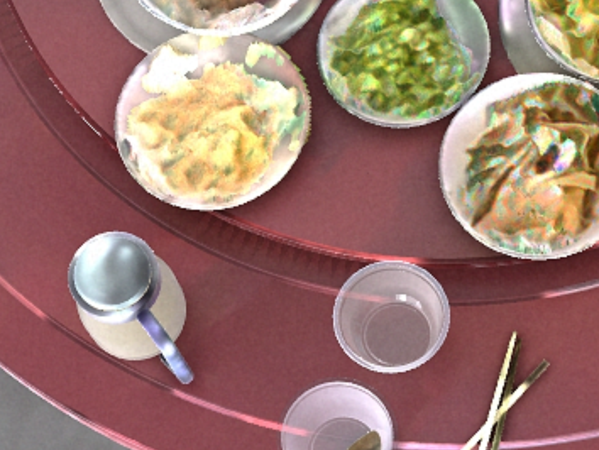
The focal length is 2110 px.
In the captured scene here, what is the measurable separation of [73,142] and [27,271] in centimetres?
15.4

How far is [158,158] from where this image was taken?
2.237m

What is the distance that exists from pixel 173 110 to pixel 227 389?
0.308m

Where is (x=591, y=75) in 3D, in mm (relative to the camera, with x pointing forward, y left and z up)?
(2216, -305, 157)

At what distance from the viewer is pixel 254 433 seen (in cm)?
218.9

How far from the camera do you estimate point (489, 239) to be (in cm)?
216.5

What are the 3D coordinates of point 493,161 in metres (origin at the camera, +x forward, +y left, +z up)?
(2.198, -0.201, 0.066)

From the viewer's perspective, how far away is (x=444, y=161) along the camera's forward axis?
7.199 ft

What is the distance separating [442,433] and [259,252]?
278mm

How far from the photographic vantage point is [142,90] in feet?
7.458

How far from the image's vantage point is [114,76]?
7.567 feet

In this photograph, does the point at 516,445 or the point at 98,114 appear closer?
the point at 516,445

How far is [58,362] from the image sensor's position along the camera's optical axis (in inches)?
88.16

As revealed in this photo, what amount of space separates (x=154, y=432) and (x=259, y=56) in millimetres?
417

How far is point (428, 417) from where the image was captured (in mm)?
2174
